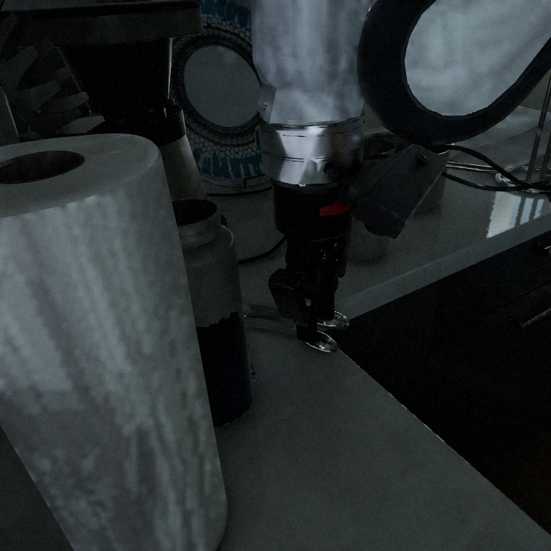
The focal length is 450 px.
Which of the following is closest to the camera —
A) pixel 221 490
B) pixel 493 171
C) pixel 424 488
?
pixel 221 490

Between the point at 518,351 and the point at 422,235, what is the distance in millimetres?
458

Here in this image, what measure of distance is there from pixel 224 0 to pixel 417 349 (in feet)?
2.692

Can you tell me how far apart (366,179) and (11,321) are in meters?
0.273

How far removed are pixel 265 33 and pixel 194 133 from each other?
0.620 m

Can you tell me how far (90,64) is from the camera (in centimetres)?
52.9

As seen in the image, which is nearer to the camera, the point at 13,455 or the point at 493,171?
the point at 13,455

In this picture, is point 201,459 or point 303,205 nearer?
point 201,459

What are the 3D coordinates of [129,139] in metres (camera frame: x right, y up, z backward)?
(-0.074, 0.069, -0.229)

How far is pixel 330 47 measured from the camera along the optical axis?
1.038ft

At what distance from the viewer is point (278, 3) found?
308mm

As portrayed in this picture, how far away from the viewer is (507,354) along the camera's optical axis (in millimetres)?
962

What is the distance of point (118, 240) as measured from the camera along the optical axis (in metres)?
0.182

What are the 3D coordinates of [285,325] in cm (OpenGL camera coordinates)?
(1.1, -5.9, -53.6)

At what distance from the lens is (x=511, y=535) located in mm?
322

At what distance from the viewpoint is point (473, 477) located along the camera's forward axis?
362 millimetres

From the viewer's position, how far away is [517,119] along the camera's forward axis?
1.075 m

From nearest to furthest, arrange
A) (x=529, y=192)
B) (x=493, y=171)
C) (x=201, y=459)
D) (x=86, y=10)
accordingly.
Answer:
(x=201, y=459), (x=86, y=10), (x=493, y=171), (x=529, y=192)

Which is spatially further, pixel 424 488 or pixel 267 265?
pixel 267 265

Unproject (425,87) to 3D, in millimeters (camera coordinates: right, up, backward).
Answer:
(80, 101, -242)

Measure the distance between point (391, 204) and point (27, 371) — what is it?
0.828 feet

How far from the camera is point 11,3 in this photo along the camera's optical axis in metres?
0.791

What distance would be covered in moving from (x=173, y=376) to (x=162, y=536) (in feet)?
0.375
